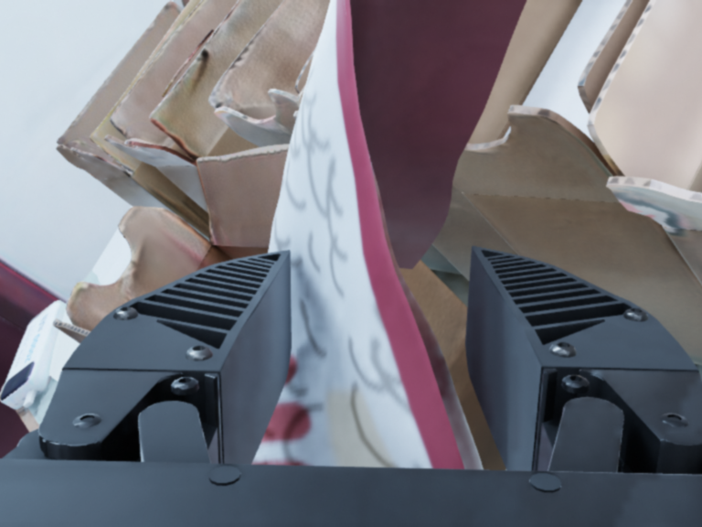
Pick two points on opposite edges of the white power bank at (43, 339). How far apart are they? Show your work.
True size ≈ 15.3 cm
Opposite edges: (16, 409), (59, 300)
Size in the image = √((59 - 16)² + (409 - 300)²) = 117 px
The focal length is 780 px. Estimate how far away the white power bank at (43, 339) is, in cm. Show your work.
Distance from the camera = focal length × true size / size in the image = 780 × 15.3 / 117 = 102.0 cm
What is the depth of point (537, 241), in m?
0.373
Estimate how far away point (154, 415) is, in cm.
9.5
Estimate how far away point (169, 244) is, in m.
0.531
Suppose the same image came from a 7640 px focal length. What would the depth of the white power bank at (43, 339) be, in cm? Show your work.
Distance from the camera = focal length × true size / size in the image = 7640 × 15.3 / 117 = 999.1 cm
